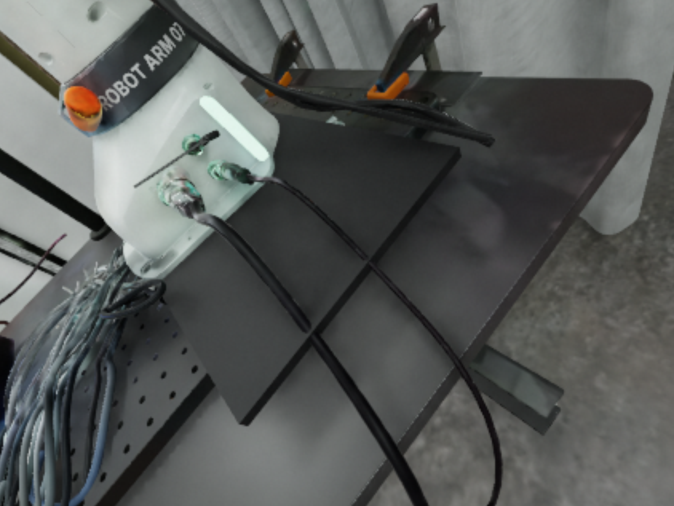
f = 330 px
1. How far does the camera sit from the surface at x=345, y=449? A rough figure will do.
roughly 19 cm
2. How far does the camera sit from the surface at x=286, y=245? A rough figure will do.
roughly 25 cm
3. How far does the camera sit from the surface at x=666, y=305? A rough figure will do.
roughly 81 cm
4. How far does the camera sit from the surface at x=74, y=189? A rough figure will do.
roughly 125 cm
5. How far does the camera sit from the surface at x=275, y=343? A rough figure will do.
roughly 20 cm
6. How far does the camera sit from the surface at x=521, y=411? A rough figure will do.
roughly 74 cm
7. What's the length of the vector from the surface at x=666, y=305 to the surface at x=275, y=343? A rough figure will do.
roughly 102 cm
